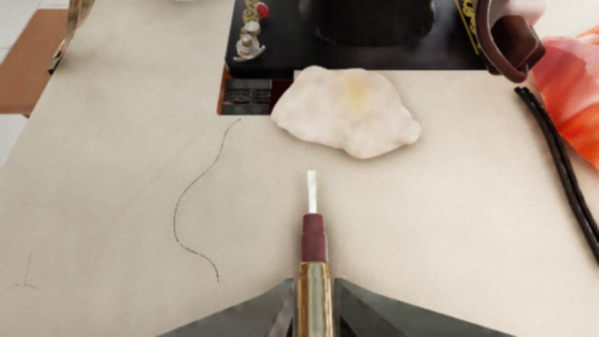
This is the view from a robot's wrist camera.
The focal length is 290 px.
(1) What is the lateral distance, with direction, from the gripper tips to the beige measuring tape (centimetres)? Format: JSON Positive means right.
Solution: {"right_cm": -12}
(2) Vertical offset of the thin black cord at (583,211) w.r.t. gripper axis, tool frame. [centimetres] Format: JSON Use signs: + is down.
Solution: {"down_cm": -3}
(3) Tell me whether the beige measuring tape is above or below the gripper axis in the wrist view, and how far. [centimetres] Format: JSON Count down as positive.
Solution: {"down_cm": -13}
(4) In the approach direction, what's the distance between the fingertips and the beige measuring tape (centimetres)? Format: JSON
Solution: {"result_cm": 6}
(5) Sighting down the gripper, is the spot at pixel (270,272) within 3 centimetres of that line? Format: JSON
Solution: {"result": true}
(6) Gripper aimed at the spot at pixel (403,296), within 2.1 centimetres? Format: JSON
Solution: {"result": false}
